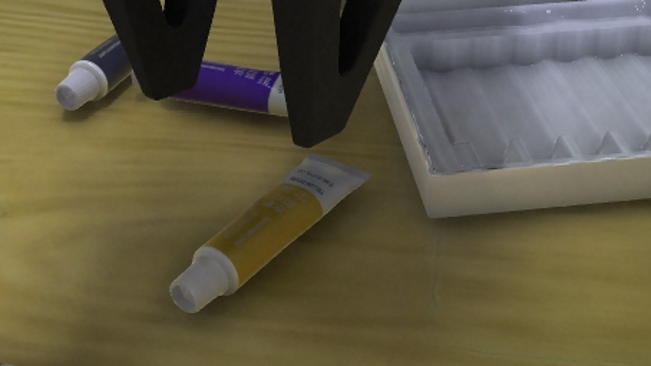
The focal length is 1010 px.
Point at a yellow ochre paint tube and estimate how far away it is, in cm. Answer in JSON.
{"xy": [287, 216], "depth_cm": 23.9}
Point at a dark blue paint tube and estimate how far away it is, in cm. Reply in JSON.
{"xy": [109, 63], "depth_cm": 30.0}
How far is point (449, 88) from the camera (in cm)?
30.1
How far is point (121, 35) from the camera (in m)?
0.205
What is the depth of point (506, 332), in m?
0.221
